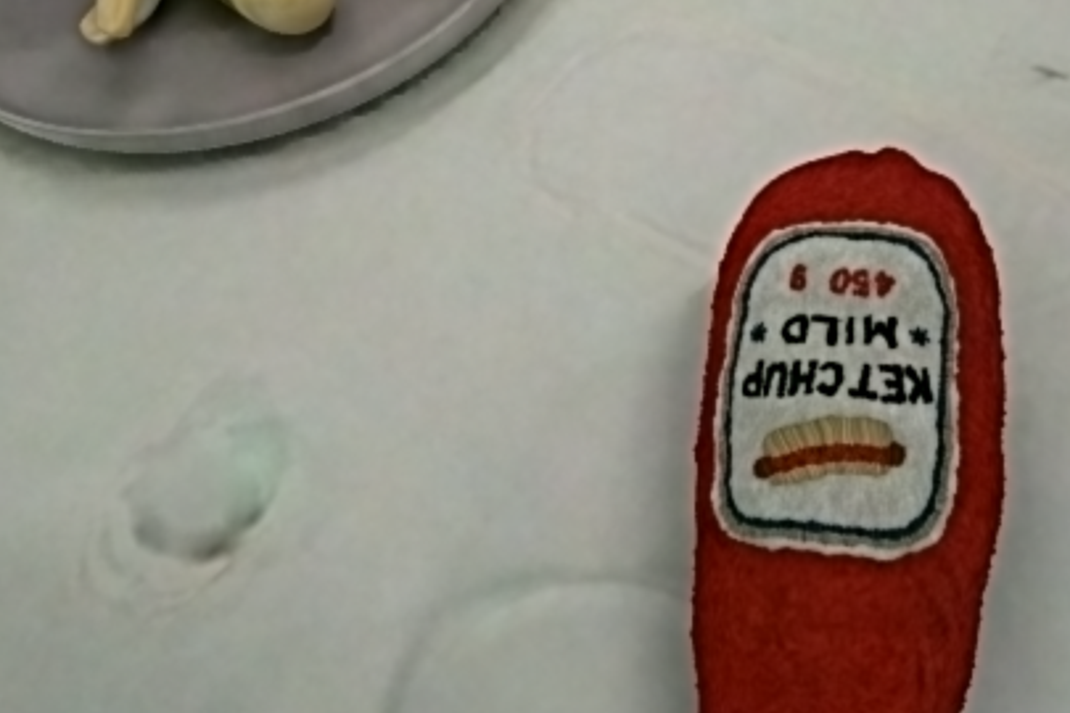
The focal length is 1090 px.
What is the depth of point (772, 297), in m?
0.26
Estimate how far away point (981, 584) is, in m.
0.24
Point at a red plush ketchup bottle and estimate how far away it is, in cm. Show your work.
Pixel: (870, 468)
Opposite edges: (694, 580), (987, 585)
Size in pixels = √((987 − 694)² + (585 − 580)²) = 293 px
True size ≈ 6.5 cm
Distance from the camera = focal length × true size / size in pixels = 1090 × 6.5 / 293 = 24.2 cm
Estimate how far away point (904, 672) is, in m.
0.22
